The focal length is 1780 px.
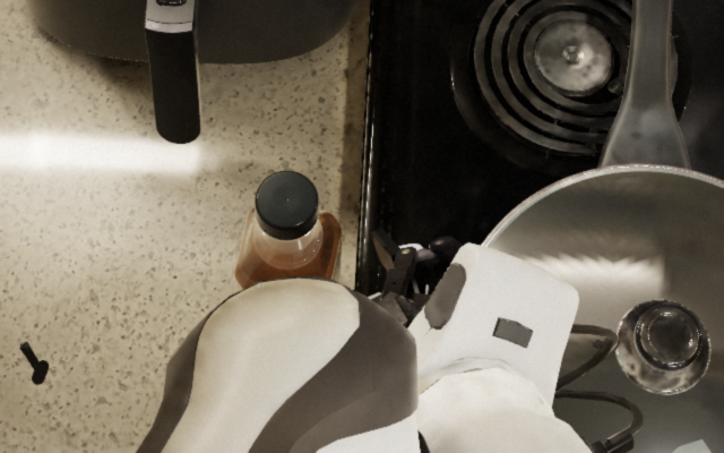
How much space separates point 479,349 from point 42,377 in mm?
236

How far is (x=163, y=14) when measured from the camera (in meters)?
1.188

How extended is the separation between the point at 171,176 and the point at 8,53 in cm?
16.0

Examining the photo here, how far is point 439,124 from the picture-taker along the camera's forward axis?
1.283 meters

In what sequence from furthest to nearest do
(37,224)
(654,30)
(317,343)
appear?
(37,224)
(654,30)
(317,343)

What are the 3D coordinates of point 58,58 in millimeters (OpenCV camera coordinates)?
(-230, -127, 1347)

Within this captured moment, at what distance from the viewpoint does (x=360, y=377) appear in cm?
68.2

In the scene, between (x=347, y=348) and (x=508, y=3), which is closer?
(x=347, y=348)

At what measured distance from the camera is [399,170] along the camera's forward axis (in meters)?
1.270

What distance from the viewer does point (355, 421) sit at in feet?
2.227

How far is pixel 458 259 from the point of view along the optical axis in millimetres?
833

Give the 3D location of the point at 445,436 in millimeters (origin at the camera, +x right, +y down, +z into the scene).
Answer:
(36, 91, 774)

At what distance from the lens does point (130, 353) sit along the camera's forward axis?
4.167 feet

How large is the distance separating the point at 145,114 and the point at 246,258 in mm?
225

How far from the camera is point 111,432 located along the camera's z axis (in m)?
1.250

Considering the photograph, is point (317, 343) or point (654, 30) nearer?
point (317, 343)

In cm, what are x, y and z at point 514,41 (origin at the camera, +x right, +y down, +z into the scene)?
(11.1, -13.4, 129.3)

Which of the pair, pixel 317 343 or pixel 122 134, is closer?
pixel 317 343

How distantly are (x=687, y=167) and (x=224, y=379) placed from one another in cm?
59.5

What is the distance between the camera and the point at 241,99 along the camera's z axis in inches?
52.77

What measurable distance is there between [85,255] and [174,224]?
0.225 feet

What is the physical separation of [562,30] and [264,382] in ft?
2.235

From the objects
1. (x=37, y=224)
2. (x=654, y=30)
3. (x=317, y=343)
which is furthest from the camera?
(x=37, y=224)
